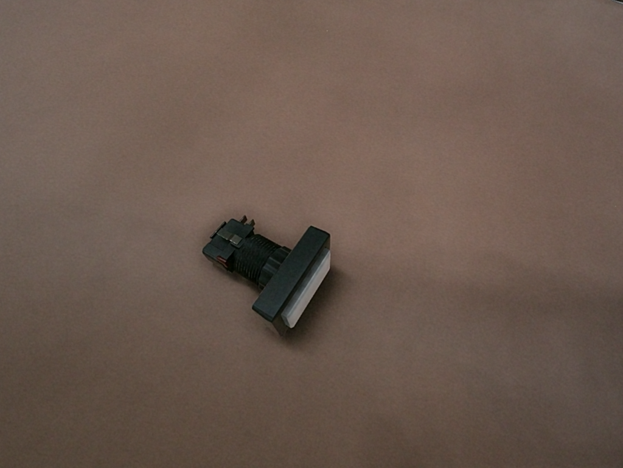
nearer to lens (pixel column 410, row 15 / pixel column 291, row 435) - pixel column 291, row 435
foreground pick, pixel column 327, row 113 vs the black plastic component located at column 246, row 253 - the black plastic component located at column 246, row 253
measured depth of pixel column 521, row 47 - 30.4 cm
pixel column 342, row 143 distance from viewpoint - 20.9 cm
pixel column 309, row 175 z distance from camera - 19.2 cm
pixel column 162, row 204 distance from lens - 16.9 cm
